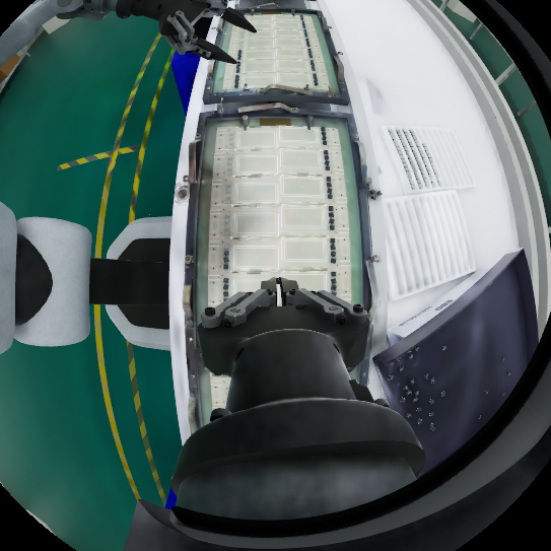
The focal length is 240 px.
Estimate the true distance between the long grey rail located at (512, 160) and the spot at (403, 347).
0.591 m

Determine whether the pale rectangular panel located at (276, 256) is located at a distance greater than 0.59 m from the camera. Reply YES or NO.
NO

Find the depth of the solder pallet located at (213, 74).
0.305 m

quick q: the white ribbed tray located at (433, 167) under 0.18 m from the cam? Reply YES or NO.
NO

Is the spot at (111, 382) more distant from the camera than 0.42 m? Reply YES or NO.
YES

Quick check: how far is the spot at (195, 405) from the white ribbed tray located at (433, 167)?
0.570 m

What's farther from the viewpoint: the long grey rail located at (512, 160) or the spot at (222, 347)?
the long grey rail located at (512, 160)

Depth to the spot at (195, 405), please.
0.277 m

